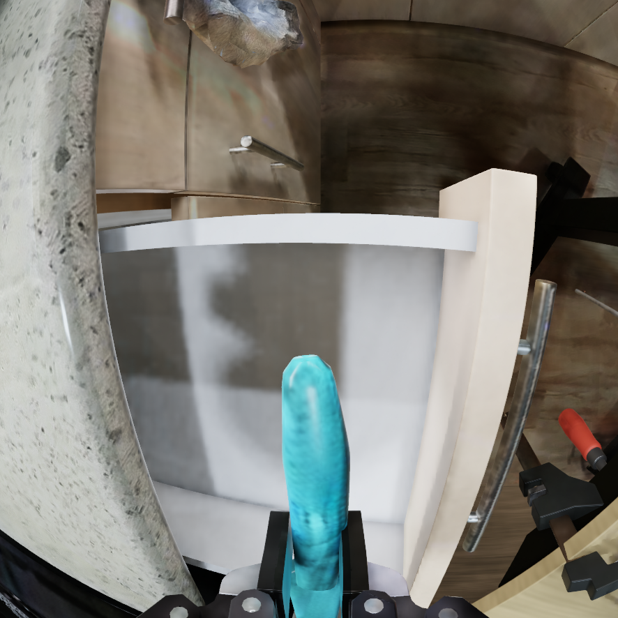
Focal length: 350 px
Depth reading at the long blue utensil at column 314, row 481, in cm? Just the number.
9
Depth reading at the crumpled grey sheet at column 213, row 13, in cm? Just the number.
20
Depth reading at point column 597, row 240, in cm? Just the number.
50
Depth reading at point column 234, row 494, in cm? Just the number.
30
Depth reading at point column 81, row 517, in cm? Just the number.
16
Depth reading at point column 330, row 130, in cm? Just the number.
86
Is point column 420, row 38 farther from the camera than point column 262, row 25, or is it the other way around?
point column 420, row 38
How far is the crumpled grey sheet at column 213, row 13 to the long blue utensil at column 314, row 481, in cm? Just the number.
32
